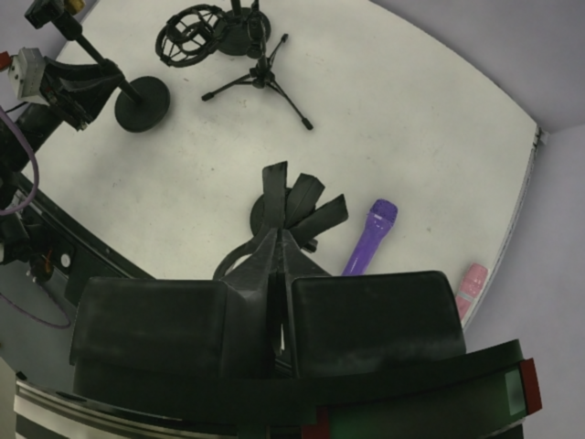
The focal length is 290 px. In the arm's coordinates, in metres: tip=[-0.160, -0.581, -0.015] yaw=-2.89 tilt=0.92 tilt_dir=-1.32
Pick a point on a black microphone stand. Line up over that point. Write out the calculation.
Black microphone stand: at (211, 45)
Going straight down, the gripper lands at: (279, 224)
Error right in the picture ≈ -0.077 m
Error up in the picture ≈ 0.204 m
Picture right, in the arm's axes = (cos(yaw), sin(yaw)) = (cos(-2.89), sin(-2.89)) = (-0.969, -0.249)
Picture up, in the arm's axes = (-sin(yaw), cos(yaw)) = (0.249, -0.969)
Move = error right × picture right + error up × picture up = -0.077 × (-0.969, -0.249) + 0.204 × (0.249, -0.969) = (0.125, -0.179) m
Goal = tip + move = (-0.160, -0.581) + (0.125, -0.179) = (-0.035, -0.760) m
Distance to move = √(0.125² + (-0.179)²) = 0.218 m
Lined up before moving (within 0.02 m)? 0.218 ≥ 0.02, so no
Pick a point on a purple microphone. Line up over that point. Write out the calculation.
Purple microphone: at (377, 224)
Going straight down, the gripper lands at: (279, 224)
Error right in the picture ≈ 0.146 m
Error up in the picture ≈ -0.015 m
Picture right, in the arm's axes = (cos(yaw), sin(yaw)) = (cos(-2.89), sin(-2.89)) = (-0.969, -0.249)
Picture up, in the arm's axes = (-sin(yaw), cos(yaw)) = (0.249, -0.969)
Move = error right × picture right + error up × picture up = 0.146 × (-0.969, -0.249) + (-0.015) × (0.249, -0.969) = (-0.145, -0.022) m
Goal = tip + move = (-0.160, -0.581) + (-0.145, -0.022) = (-0.305, -0.603) m
Distance to move = √((-0.145)² + (-0.022)²) = 0.147 m
Lined up before moving (within 0.02 m)? 0.147 ≥ 0.02, so no
